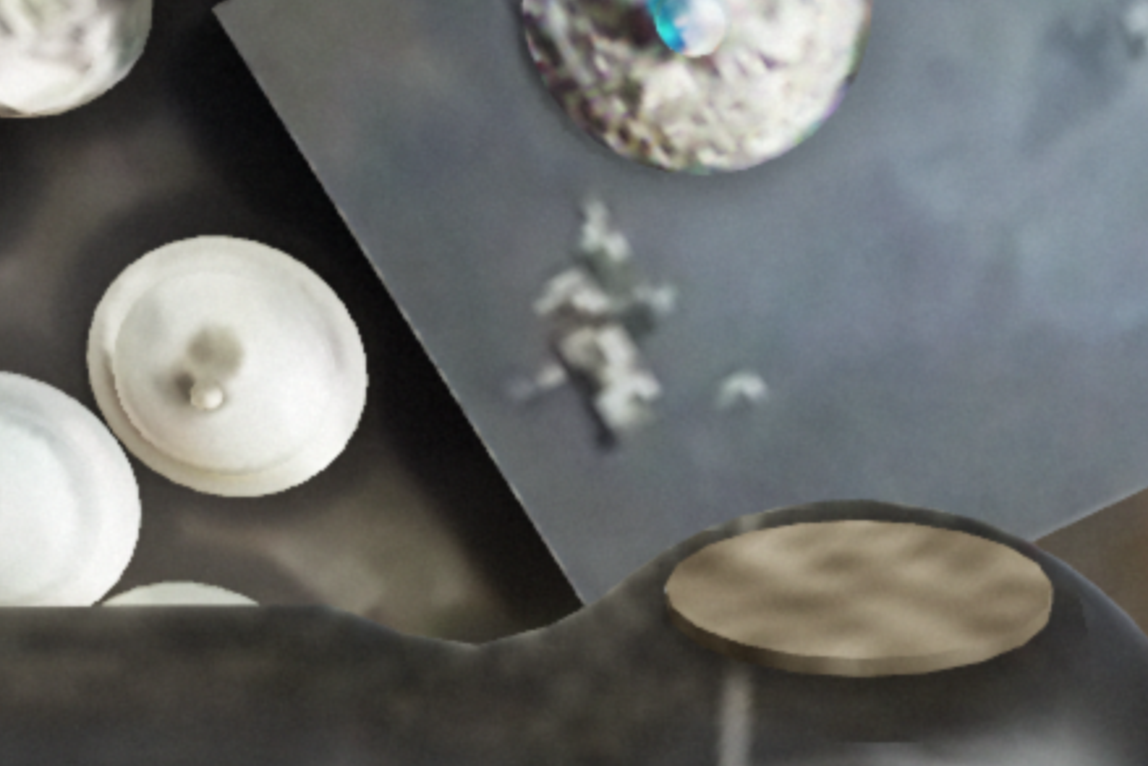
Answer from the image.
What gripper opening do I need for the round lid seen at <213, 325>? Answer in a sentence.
The round lid seen at <213, 325> is roughly 2.7cm across.

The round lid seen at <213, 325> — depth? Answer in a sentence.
In this image, the depth of the round lid seen at <213, 325> is roughly 17.0cm.

